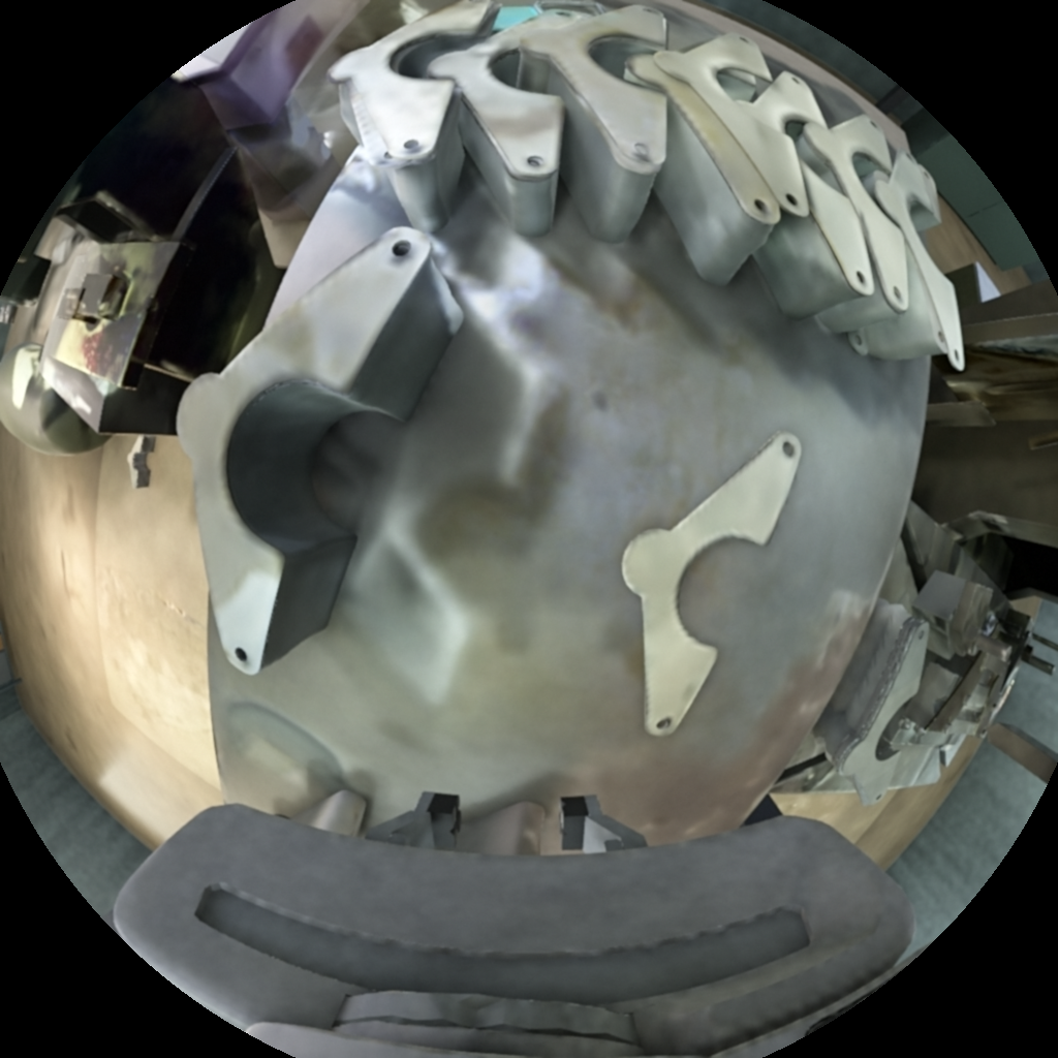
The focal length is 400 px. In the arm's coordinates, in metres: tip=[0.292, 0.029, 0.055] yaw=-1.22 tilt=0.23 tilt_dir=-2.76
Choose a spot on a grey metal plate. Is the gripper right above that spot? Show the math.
Grey metal plate: at (909, 676)
Where the gripper would land: (514, 703)
Error right in the picture ≈ 0.293 m
Error up in the picture ≈ -0.004 m
Picture right, in the arm's axes = (cos(yaw), sin(yaw)) = (cos(-1.22), sin(-1.22)) = (0.344, -0.939)
Picture up, in the arm's axes = (-sin(yaw), cos(yaw)) = (0.939, 0.344)
Move = error right × picture right + error up × picture up = 0.293 × (0.344, -0.939) + (-0.004) × (0.939, 0.344) = (0.097, -0.277) m
Target = tip + move = (0.292, 0.029) + (0.097, -0.277) = (0.389, -0.248) m
Distance to move = √(0.097² + (-0.277)²) = 0.293 m
Lined up (within 0.02 m)? 0.293 ≥ 0.02, so no
